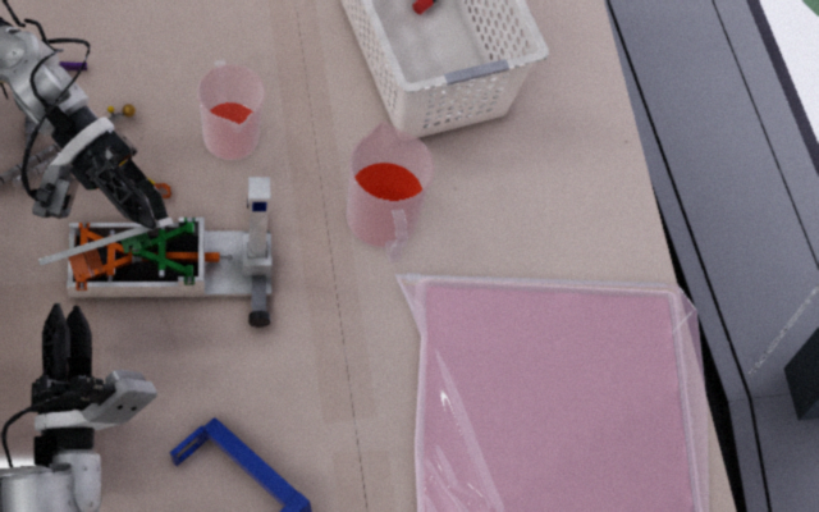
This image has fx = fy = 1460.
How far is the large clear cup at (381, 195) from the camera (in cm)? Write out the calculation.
Physical span ≈ 13.9 cm
Edge pixels: (366, 243), (403, 132)
Span in the image = √((403 − 366)² + (243 − 132)²) = 117 px
Depth = focal length × physical span ÷ span in the image = 1460 × 13.9 ÷ 117 = 173.5 cm
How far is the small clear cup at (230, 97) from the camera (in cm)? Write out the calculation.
Physical span ≈ 11.4 cm
Edge pixels: (221, 158), (235, 64)
Span in the image = √((235 − 221)² + (158 − 64)²) = 95 px
Depth = focal length × physical span ÷ span in the image = 1460 × 11.4 ÷ 95 = 175.2 cm
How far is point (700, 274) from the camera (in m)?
2.093
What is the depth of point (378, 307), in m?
1.645
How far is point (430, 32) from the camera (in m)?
1.827
